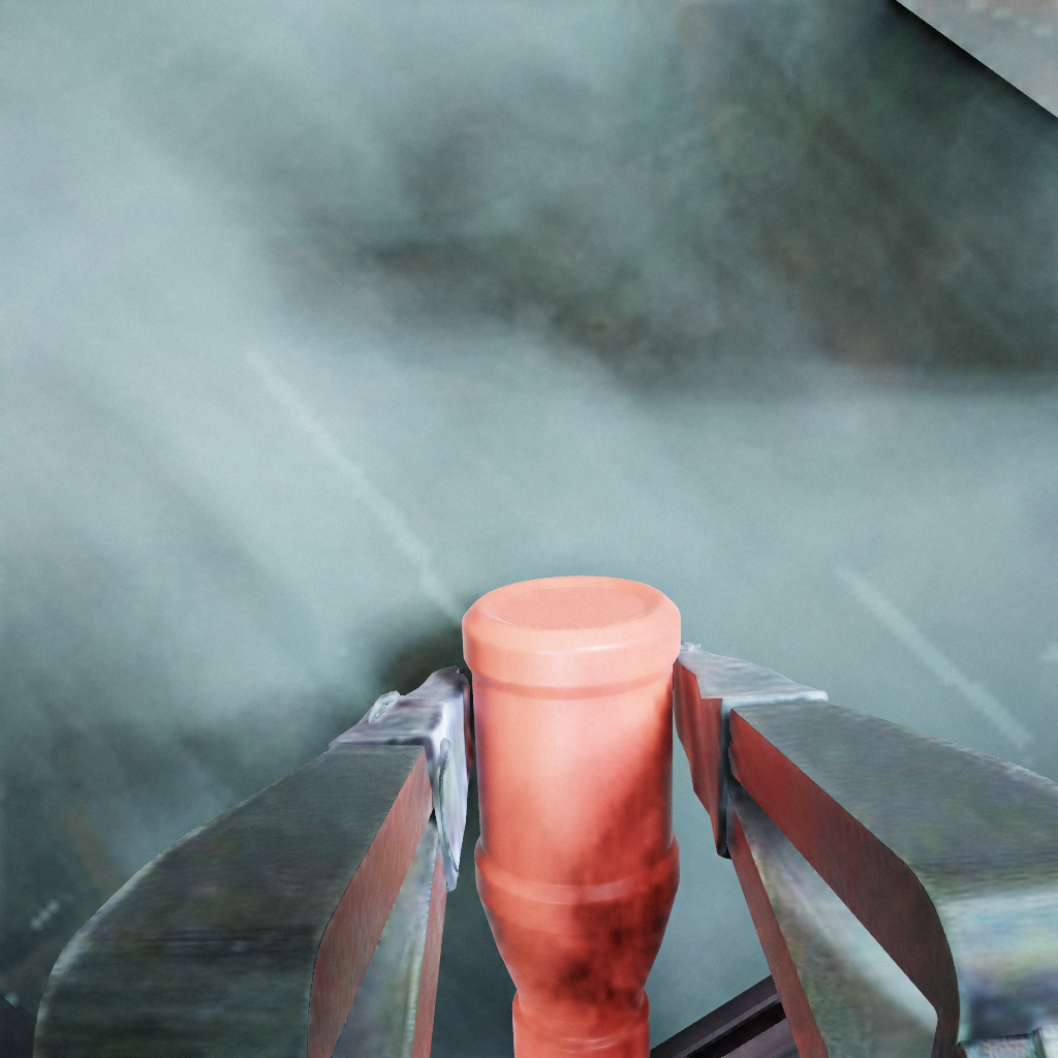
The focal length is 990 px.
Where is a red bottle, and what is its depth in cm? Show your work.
Pixel: (593, 909)
Edge pixels: (479, 817), (672, 817)
Apparent size = 672 - 479 = 193 px
Real size: about 2.7 cm
Depth = focal length * real size / apparent size = 990 * 2.7 / 193 = 13.8 cm
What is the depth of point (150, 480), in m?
0.176
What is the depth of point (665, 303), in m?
0.169
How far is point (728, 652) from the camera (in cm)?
18.4
